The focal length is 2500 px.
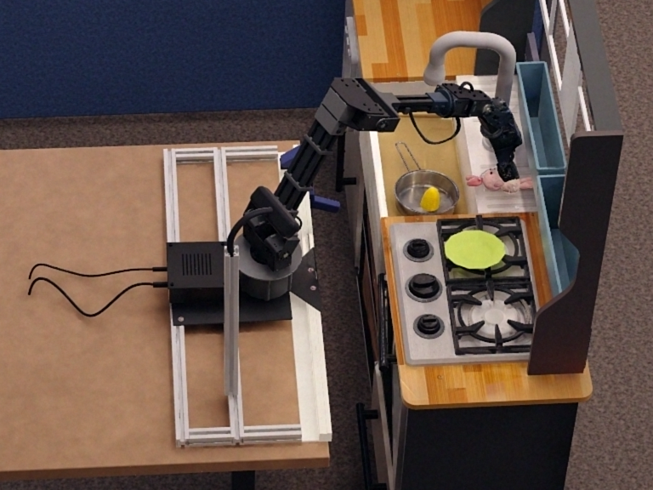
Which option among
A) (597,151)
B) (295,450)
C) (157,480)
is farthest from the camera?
(157,480)

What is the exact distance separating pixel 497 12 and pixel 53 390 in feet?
3.27

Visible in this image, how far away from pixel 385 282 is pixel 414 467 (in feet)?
0.98

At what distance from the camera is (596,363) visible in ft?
14.91

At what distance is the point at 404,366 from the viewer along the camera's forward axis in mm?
3846

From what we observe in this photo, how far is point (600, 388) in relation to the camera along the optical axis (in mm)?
4508

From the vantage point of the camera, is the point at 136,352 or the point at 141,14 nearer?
the point at 136,352

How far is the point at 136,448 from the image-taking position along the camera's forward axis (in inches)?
146.95

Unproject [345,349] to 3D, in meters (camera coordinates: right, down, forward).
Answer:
(0.035, 0.189, 4.551)

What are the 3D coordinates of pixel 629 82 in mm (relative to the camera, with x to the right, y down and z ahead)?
(610, -328, 5036)

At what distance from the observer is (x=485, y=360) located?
12.627 feet

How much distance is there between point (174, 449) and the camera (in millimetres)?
3734

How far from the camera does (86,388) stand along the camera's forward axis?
3806 mm

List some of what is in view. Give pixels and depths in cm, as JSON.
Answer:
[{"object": "faucet", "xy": [498, 43], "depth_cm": 398.6}, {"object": "silver metal pot", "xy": [411, 183], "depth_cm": 421.4}, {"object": "lime green plate", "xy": [486, 246], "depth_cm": 396.9}]

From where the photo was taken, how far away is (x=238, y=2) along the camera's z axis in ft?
15.38

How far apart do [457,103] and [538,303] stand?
1.123ft

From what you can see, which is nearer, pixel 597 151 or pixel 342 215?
pixel 597 151

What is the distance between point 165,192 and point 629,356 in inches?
39.38
